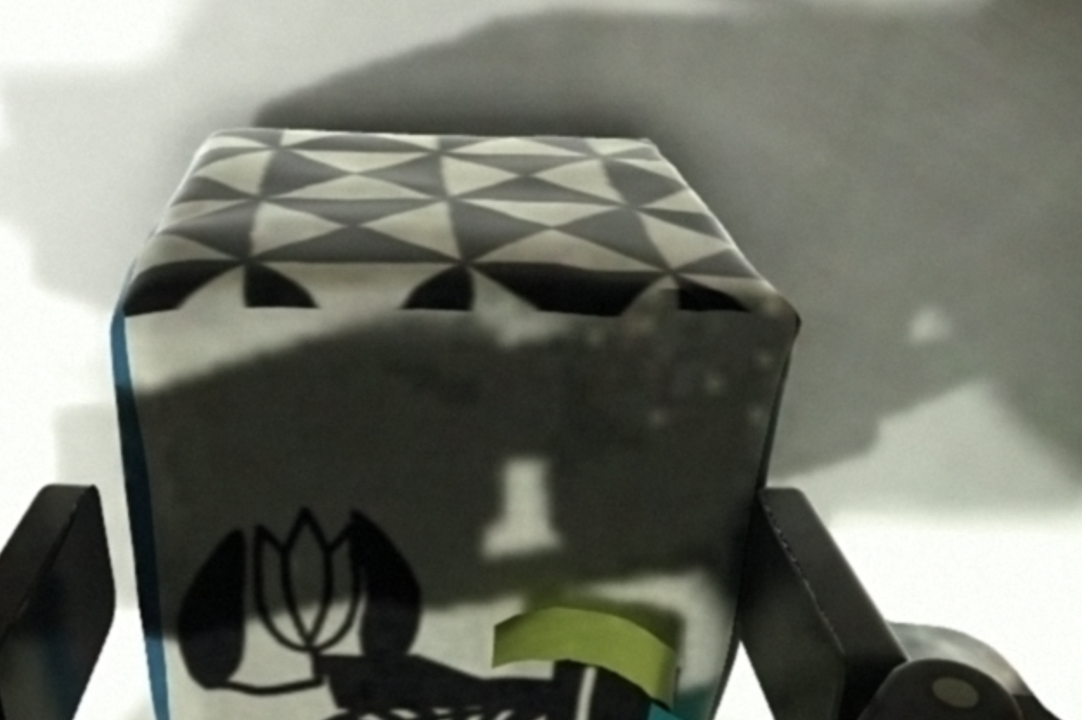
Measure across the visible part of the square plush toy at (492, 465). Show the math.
True size ≈ 7.9 cm
Endpoints: (121, 461), (768, 468)
Size in pixels = sqrt((768 - 121)^2 + (468 - 461)^2) = 647 px
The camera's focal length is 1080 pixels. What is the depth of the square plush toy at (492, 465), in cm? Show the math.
Depth = focal length * true size / size in pixels = 1080 * 7.9 / 647 = 13.2 cm
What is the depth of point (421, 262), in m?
0.127
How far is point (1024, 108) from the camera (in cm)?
19.2
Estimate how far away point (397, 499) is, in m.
0.133
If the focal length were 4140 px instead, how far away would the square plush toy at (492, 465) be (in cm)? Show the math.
Depth = focal length * true size / size in pixels = 4140 * 7.9 / 647 = 50.6 cm
